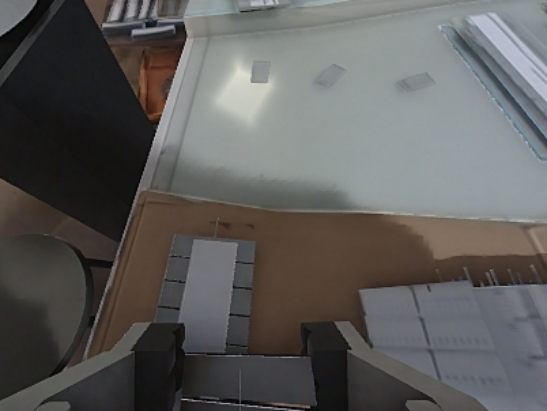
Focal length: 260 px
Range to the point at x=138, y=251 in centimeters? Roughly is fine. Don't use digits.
Twelve centimetres
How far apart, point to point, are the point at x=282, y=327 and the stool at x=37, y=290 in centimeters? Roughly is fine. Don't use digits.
Fifty-two centimetres
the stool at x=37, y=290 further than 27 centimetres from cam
Yes
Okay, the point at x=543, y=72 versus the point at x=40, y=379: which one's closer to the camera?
The point at x=543, y=72
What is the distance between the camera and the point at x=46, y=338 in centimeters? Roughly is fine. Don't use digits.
Thirty-nine centimetres
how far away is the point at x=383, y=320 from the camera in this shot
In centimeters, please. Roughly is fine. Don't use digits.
Eleven centimetres
